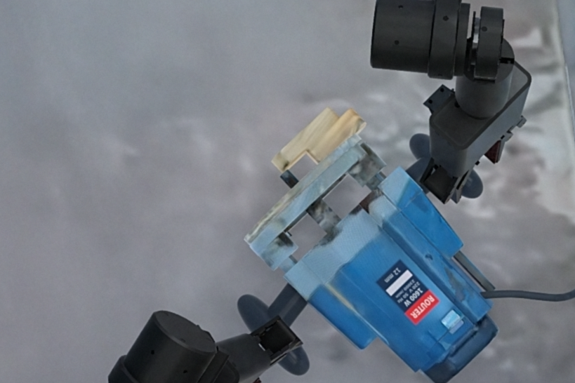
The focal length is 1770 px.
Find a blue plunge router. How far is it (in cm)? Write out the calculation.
Position in the image: (427, 324)
Opposite edges: (353, 346), (415, 134)
Size in the image = √((415 - 353)² + (346 - 134)²) = 221 px
True size ≈ 22.9 cm
Depth = focal length · true size / size in the image = 1770 · 22.9 / 221 = 183.4 cm
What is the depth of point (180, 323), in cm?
141.3
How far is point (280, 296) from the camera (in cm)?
182.0
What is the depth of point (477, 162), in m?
1.653
